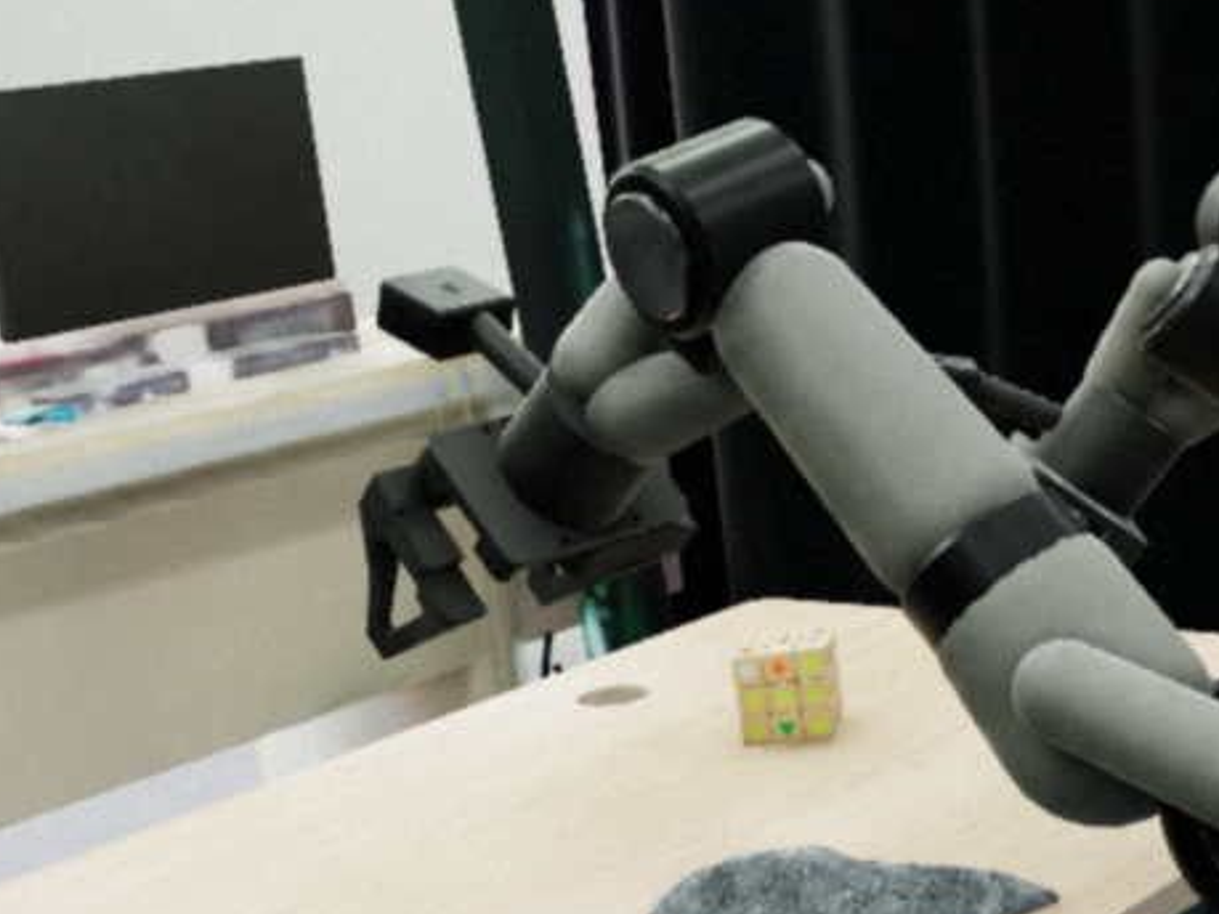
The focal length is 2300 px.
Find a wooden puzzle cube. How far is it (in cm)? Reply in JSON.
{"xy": [782, 710], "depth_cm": 138.5}
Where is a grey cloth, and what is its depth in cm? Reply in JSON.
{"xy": [896, 902], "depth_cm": 106.6}
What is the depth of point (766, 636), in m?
1.424
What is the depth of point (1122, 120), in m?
2.506
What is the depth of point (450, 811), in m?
1.353
